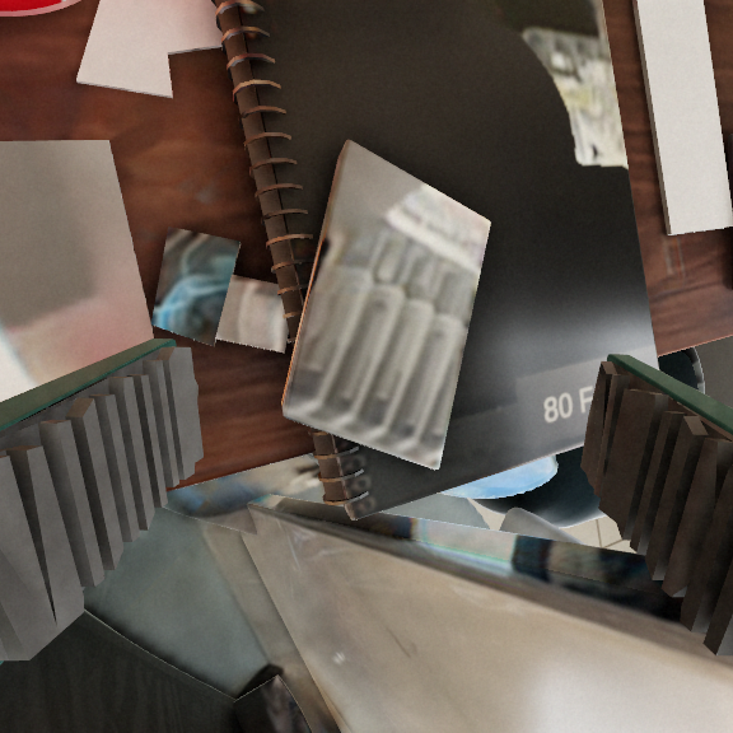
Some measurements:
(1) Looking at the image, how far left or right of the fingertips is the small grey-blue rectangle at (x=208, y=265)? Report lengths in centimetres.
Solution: left by 6.5 centimeters
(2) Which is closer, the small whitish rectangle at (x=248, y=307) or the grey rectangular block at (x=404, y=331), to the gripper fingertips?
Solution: the grey rectangular block
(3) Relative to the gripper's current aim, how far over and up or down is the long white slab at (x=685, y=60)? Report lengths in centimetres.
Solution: right by 16.1 centimeters and up by 12.0 centimeters
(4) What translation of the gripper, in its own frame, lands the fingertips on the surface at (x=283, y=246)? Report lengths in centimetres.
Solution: left by 4.0 centimeters, up by 2.6 centimeters and forward by 8.1 centimeters
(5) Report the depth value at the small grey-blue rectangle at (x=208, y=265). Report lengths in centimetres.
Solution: around 14.9 centimeters
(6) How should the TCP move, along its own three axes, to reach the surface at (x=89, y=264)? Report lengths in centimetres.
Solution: left by 10.1 centimeters, up by 2.1 centimeters and forward by 7.1 centimeters
